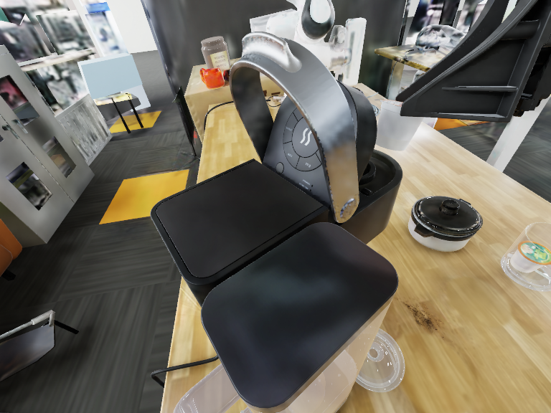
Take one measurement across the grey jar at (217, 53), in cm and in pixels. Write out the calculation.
True size ~ 17.2 cm
Endpoints: (203, 56), (228, 51)
Size in the image = sqrt((228 - 203)**2 + (56 - 51)**2) = 25 px
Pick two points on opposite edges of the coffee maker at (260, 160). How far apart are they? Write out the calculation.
True size ~ 22.3 cm
Endpoints: (150, 212), (372, 108)
Size in the image = sqrt((372 - 150)**2 + (212 - 108)**2) = 245 px
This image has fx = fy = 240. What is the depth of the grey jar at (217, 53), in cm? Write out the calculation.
Distance = focal length * true size / size in the image = 240 * 17.2 / 25 = 165.1 cm
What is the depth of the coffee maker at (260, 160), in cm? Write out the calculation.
Distance = focal length * true size / size in the image = 240 * 22.3 / 245 = 21.8 cm
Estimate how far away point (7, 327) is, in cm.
128.1
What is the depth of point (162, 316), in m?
1.248
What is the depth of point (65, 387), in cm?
104.9
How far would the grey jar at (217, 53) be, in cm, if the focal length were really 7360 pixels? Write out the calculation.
Distance = focal length * true size / size in the image = 7360 * 17.2 / 25 = 5063.7 cm
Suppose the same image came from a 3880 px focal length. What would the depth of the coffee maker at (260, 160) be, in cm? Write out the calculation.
Distance = focal length * true size / size in the image = 3880 * 22.3 / 245 = 353.2 cm
